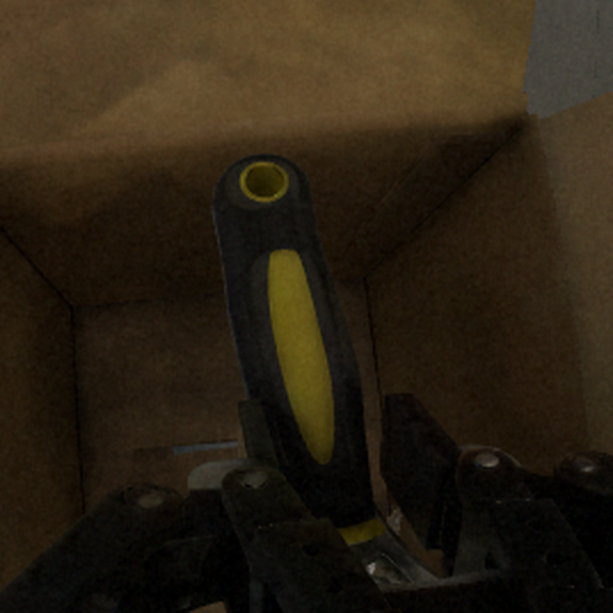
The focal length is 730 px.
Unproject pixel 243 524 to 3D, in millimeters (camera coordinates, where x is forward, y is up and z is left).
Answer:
(110, -34, 9)

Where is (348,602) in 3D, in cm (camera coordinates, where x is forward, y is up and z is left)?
(8.5, -3.6, -0.6)

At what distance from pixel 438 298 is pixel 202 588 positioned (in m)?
0.266

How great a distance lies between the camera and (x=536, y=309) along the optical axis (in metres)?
0.260

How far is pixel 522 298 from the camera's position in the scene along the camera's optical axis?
0.270 meters

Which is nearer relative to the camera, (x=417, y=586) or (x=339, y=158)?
(x=417, y=586)

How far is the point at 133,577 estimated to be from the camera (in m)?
0.102

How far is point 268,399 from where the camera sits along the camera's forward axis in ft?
0.548

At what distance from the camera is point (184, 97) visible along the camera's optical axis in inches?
8.62

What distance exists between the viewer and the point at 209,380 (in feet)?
1.544

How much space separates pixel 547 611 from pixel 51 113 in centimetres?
19.5

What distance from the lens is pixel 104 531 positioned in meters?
0.104

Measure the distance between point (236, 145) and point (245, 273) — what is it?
76mm

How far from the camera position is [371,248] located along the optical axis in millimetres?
414

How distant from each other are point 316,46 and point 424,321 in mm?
200

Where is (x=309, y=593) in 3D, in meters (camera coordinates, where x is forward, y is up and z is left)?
(0.087, -0.036, -0.001)

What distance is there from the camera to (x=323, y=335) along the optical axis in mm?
174

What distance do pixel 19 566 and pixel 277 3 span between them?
8.96 inches

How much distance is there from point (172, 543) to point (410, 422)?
63mm
